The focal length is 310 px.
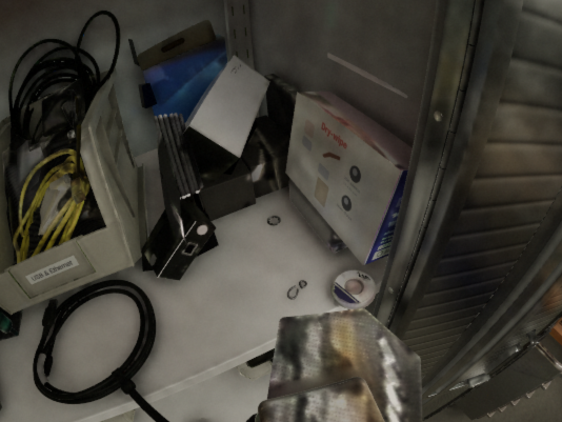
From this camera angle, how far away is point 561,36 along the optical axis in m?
0.105

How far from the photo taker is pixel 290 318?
0.543 ft

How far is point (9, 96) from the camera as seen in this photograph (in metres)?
0.329

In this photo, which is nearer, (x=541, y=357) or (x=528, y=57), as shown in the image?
(x=528, y=57)

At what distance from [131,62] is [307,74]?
0.982 feet

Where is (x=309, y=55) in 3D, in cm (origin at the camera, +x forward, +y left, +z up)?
(33.8, -2.9, 18.4)

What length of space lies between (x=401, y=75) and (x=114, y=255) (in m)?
0.310

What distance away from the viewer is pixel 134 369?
0.778 feet

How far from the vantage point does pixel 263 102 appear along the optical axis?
541 millimetres

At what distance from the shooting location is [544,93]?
0.131 meters

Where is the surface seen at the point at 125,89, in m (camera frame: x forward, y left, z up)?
(0.460, 0.266, 0.202)

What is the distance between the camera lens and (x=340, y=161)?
0.861ft

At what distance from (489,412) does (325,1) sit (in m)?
1.402

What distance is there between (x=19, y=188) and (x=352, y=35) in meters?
0.433

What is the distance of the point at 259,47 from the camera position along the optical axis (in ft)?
1.541

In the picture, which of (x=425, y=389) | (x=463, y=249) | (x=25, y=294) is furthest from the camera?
(x=425, y=389)

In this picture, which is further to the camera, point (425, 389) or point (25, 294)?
point (425, 389)
